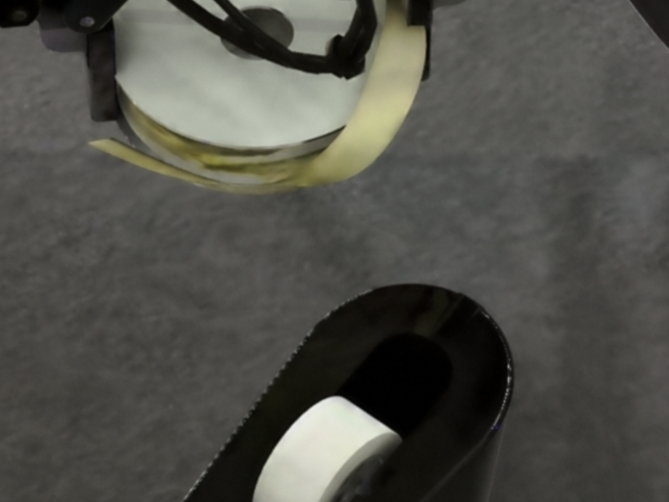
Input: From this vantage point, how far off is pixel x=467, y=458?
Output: 1.41 metres
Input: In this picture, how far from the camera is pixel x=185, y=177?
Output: 1.40 metres
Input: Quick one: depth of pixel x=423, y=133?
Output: 1.57 metres
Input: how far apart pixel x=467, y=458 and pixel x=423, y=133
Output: 0.18 metres
